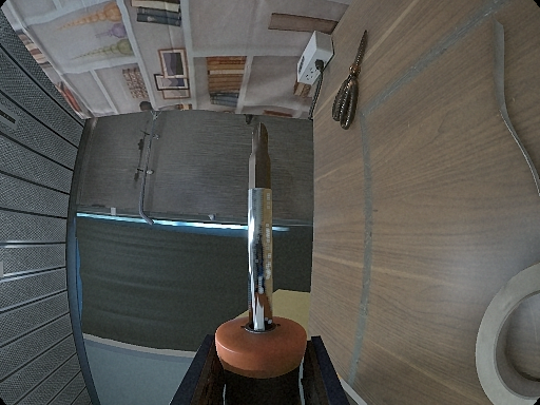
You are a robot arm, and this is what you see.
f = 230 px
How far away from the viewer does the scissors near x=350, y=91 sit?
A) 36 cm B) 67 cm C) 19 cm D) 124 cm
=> A) 36 cm
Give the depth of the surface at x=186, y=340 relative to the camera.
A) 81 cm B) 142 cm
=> B) 142 cm
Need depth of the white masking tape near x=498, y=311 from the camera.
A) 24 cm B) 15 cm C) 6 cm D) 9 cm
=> D) 9 cm
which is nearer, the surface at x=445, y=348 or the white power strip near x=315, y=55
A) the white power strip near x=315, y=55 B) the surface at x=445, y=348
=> B) the surface at x=445, y=348
